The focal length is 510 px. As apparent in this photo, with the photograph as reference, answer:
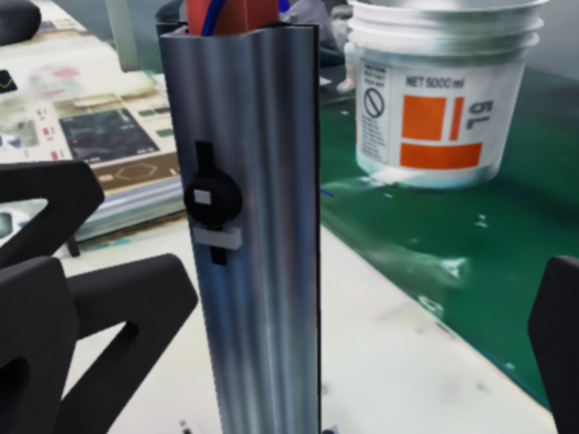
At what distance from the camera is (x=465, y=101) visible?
549 millimetres

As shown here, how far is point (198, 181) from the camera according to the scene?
121 millimetres

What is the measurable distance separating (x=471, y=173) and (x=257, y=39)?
0.534 meters

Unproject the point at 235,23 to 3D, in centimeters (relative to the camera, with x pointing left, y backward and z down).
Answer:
(1.2, -11.3, -4.2)

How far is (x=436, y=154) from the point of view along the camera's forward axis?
1.909 feet

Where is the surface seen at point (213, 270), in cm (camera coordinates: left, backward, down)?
(2.1, -14.0, 1.5)

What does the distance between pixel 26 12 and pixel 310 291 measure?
69.09 inches

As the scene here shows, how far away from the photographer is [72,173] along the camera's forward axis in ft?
0.493

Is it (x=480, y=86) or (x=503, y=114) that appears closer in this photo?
(x=480, y=86)

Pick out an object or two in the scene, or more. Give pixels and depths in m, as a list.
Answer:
- white bucket [477,45]: 0.518 m
- silver grooved bar [245,161]: 0.120 m

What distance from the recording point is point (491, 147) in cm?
59.4

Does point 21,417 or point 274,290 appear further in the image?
point 274,290

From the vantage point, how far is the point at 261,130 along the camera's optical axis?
123 millimetres

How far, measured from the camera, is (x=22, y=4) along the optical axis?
61.92 inches

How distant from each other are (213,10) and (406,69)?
47.4 cm

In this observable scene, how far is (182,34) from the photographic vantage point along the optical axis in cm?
11.4

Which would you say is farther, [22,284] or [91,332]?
[91,332]
